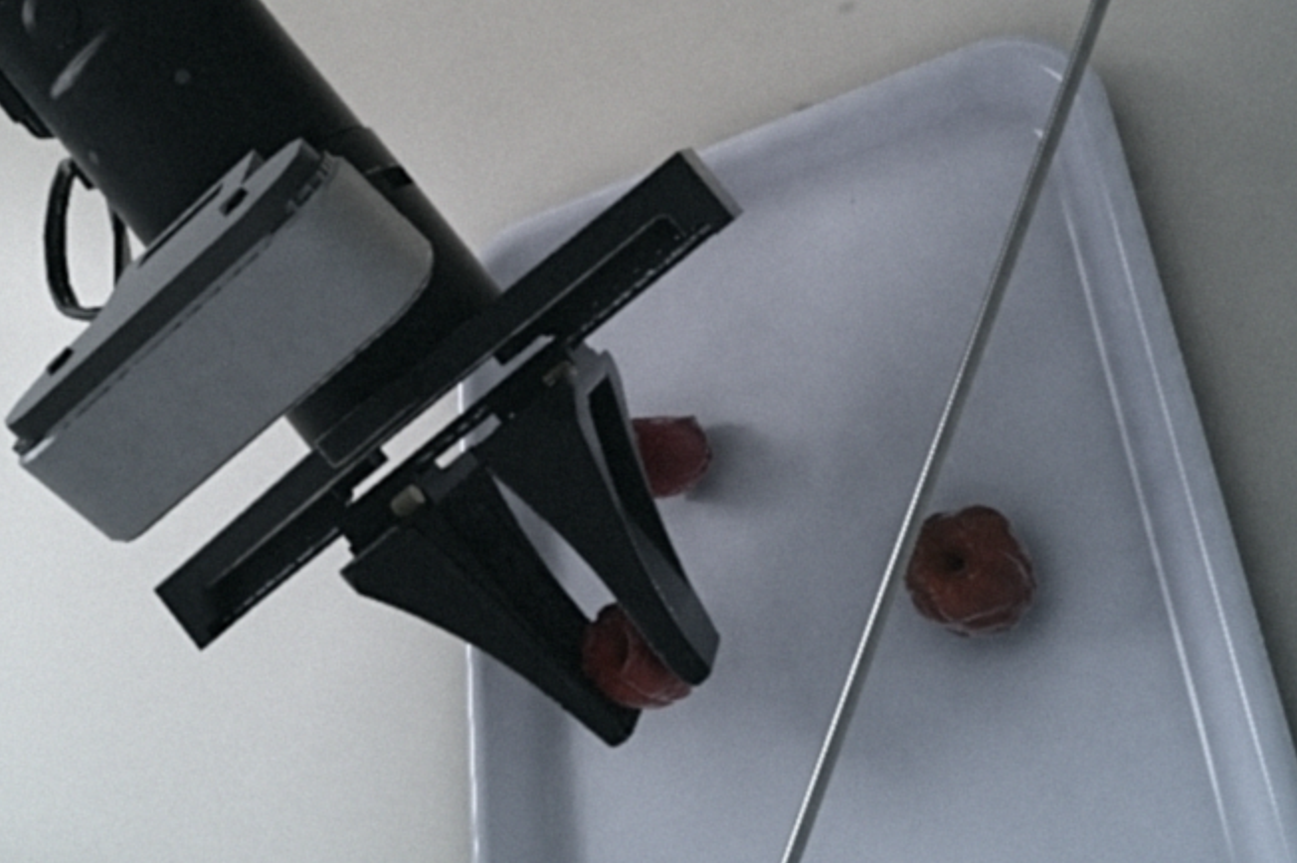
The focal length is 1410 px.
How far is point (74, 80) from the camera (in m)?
0.305
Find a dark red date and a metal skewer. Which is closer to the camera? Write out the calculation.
Dark red date: pixel (993, 587), depth: about 29.2 cm
Metal skewer: pixel (878, 613), depth: about 19.8 cm
Comparison: 19.8 < 29.2
Closer to the camera: metal skewer
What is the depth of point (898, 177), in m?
0.363
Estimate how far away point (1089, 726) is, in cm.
29.2
